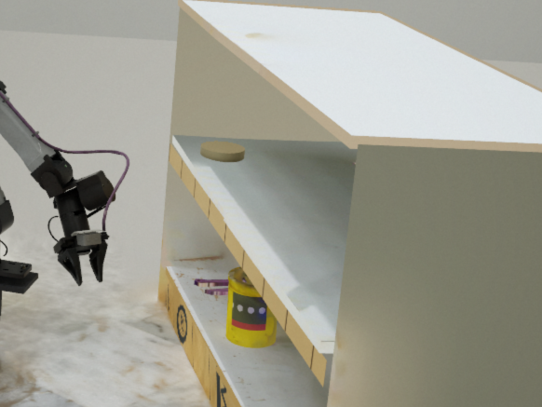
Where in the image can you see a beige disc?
[219,148]

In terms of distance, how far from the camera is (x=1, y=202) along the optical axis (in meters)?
2.622

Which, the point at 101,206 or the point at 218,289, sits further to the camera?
the point at 218,289

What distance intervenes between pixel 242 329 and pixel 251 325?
0.073 ft

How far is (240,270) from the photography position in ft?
8.335

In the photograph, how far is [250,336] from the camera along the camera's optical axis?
2.492m

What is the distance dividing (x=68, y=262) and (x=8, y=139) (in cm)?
29.2

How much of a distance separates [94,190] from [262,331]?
0.467 meters

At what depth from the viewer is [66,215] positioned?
255.6 centimetres

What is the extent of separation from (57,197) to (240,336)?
1.645 feet

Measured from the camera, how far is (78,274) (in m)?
2.521

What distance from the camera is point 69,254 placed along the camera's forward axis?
251.2 centimetres

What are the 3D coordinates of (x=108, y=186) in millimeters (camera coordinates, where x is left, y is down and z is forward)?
(351, -36, 2566)

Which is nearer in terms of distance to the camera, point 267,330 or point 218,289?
point 267,330

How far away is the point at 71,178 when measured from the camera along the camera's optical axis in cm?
260.5

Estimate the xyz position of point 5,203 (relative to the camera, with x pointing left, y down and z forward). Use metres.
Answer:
(0.589, 0.000, 2.630)

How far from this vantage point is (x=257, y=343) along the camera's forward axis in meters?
2.498
